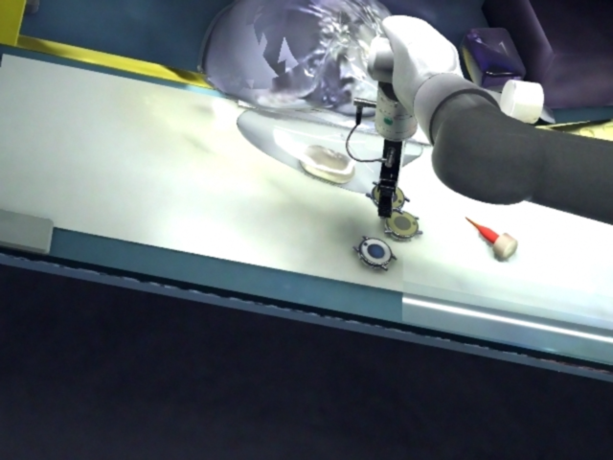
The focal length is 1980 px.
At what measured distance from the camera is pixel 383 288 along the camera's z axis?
2.714 metres

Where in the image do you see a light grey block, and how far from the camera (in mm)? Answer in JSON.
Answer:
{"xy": [18, 234], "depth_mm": 2590}

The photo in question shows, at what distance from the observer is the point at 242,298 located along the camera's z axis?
8.711ft

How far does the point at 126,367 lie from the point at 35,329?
172 mm

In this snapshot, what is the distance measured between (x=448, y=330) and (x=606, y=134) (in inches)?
19.69

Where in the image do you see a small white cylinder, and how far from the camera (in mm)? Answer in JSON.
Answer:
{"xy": [515, 100], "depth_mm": 2926}

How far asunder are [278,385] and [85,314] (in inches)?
14.26

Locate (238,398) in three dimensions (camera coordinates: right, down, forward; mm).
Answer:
(-118, 294, 3464)

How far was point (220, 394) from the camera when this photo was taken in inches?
136.16

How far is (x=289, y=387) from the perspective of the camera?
350.7 cm

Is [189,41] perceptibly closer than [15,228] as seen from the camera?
No

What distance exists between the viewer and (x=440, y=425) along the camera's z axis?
139.47 inches

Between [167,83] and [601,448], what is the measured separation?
1.225 metres

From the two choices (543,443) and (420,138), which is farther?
(543,443)

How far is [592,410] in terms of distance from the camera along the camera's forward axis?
3657mm

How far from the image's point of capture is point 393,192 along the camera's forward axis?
2.660m

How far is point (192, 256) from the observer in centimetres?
266.1

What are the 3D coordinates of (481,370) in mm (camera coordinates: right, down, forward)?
(322, 259, 3647)

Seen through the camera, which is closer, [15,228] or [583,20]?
[15,228]
